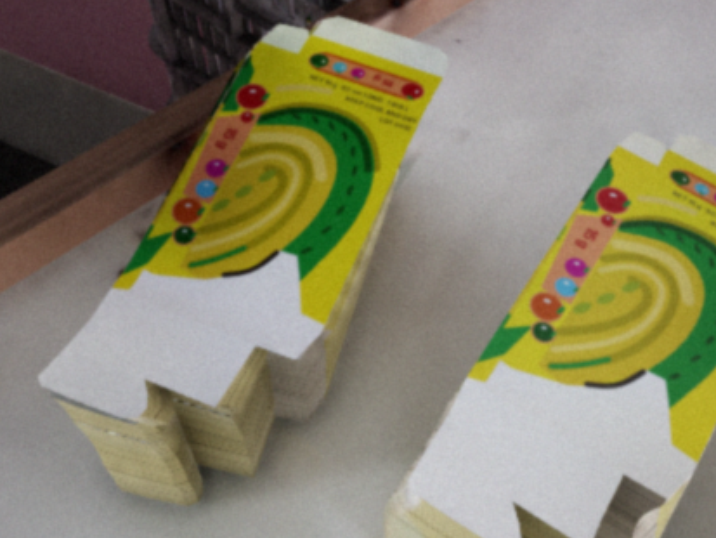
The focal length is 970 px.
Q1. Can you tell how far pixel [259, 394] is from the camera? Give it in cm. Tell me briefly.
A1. The photo places pixel [259, 394] at a depth of 35.6 cm.

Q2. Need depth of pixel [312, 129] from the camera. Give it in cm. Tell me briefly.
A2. Pixel [312, 129] lies at roughly 35.6 cm from the camera.

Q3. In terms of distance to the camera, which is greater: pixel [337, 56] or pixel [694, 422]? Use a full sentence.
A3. Comparing pixel [337, 56] with pixel [694, 422], the object at greater depth is pixel [337, 56].

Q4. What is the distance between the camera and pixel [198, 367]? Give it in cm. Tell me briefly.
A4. Looking through the camera, pixel [198, 367] is about 31.1 cm away.

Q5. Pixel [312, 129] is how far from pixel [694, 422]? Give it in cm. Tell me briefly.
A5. Between pixel [694, 422] and pixel [312, 129], the distance is 16.6 cm.

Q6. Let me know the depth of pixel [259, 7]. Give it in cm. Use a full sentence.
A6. In this image, the depth of pixel [259, 7] is roughly 70.6 cm.

